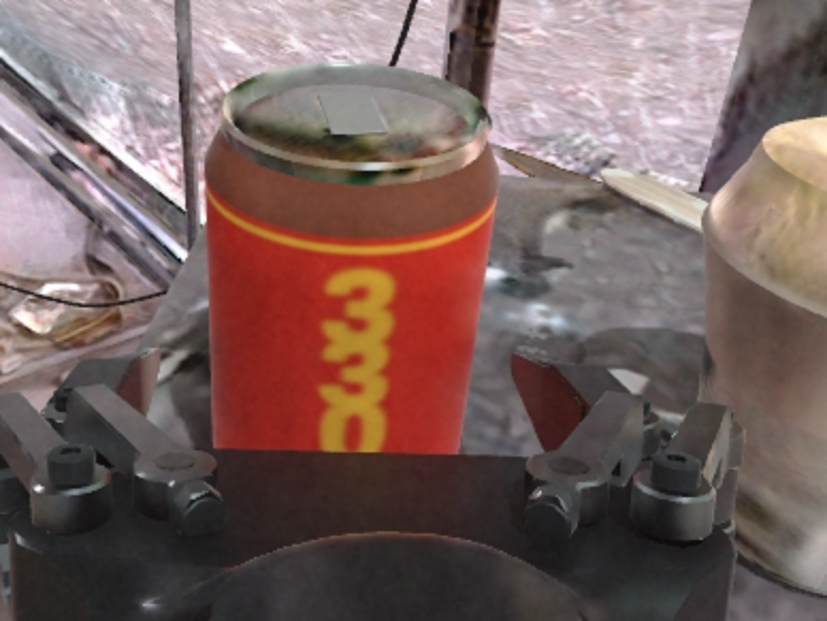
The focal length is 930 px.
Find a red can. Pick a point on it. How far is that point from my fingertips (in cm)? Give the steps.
Where the fingertips would meet: pixel (335, 355), depth ≈ 23.5 cm
Red can: pixel (371, 237), depth ≈ 18.1 cm
Forward = object depth − fingertip depth = 18.1 − 23.5 = -5.4 cm
Right of the fingertips ≈ 0.6 cm
Down from the fingertips ≈ -2.8 cm
Straight-line distance = √(forward² + right² + down²) = √((-5.4)² + 0.6² + (-2.8)²) = 6.1 cm
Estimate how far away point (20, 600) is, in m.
0.12
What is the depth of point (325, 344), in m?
0.20
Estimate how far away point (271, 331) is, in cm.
19.8
